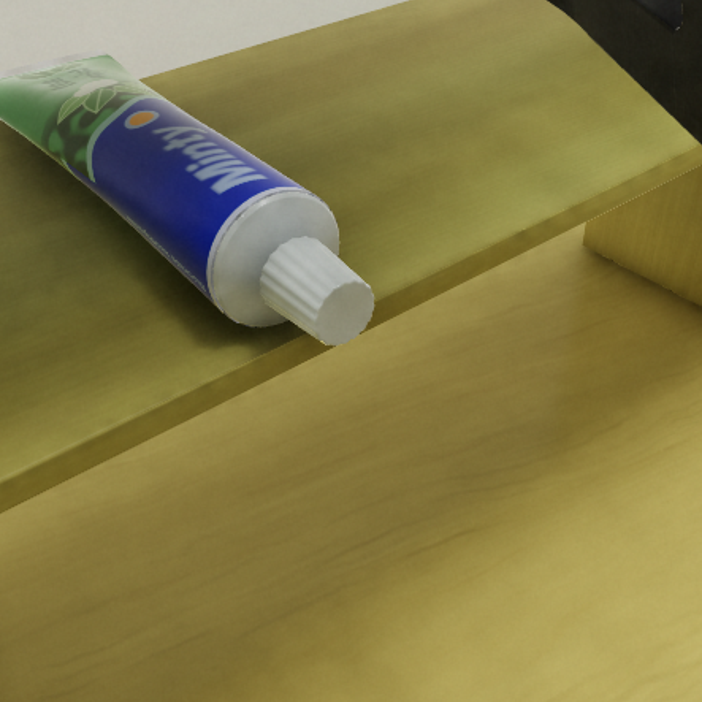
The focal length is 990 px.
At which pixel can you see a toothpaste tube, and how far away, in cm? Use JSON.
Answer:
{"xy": [144, 183], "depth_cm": 22.6}

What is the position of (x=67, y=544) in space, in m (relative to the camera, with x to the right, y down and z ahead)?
(-0.115, 0.078, 0.400)

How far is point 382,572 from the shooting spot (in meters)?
0.390

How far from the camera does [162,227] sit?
22.0 cm

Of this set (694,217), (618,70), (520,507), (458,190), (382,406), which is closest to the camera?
(458,190)

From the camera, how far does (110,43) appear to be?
40.7cm

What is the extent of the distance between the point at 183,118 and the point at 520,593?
0.231 m

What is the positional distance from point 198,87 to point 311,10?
0.146m

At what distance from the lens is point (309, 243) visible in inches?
7.99

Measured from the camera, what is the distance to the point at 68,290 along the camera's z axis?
23.4 centimetres

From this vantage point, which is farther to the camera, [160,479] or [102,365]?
[160,479]

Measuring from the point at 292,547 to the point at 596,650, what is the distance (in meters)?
0.121

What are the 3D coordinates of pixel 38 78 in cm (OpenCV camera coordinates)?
(-9.4, -8.2, 29.6)

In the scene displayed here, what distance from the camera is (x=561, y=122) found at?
0.307 meters

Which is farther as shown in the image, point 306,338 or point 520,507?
point 520,507

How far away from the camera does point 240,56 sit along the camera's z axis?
0.350 m

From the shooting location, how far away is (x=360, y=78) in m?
0.334

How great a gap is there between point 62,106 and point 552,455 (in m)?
0.268
